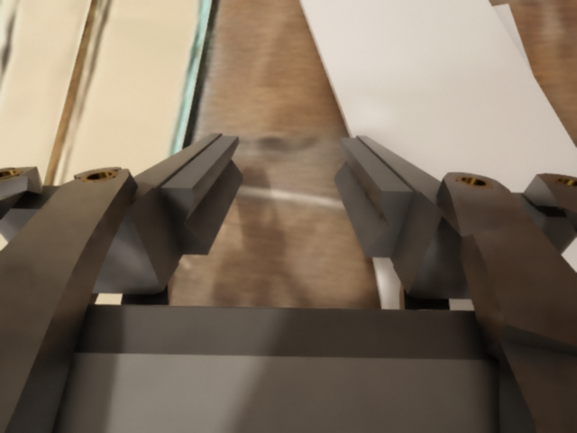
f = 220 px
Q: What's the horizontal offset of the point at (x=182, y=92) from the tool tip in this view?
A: Looks like 2.6 in to the left.
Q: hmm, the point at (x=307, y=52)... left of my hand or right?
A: For the point at (x=307, y=52), it's right.
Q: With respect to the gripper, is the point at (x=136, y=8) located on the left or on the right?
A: Hmm, left.
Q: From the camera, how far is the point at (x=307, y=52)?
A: 5.2 in.
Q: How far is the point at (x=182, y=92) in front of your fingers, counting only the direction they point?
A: 2.0 in forward.
